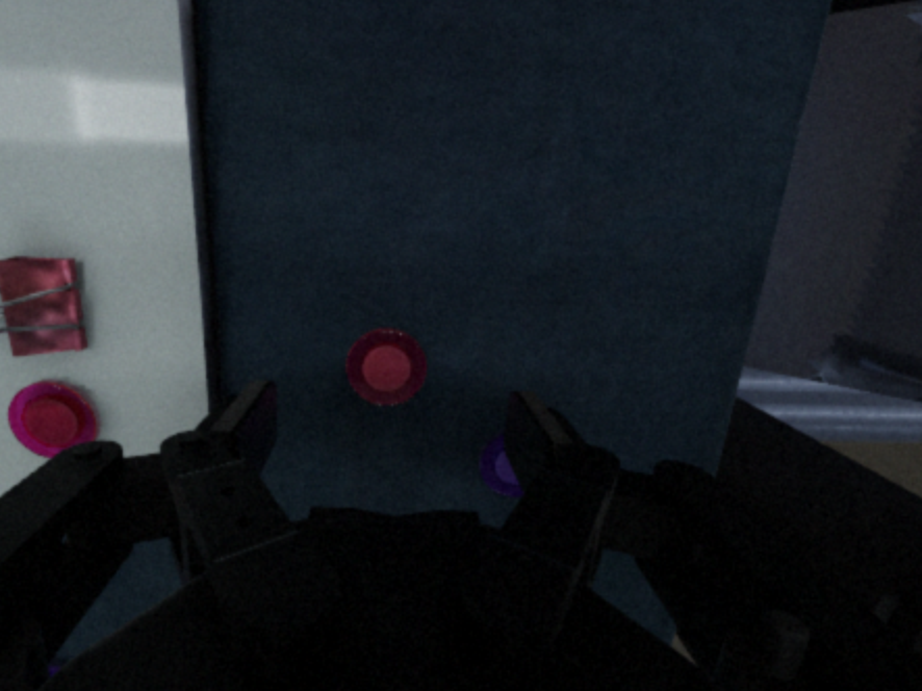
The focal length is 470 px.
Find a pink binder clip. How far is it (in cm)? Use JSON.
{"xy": [44, 329], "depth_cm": 15.9}
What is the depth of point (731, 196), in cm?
17.1
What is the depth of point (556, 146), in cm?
16.4
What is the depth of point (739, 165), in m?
0.17
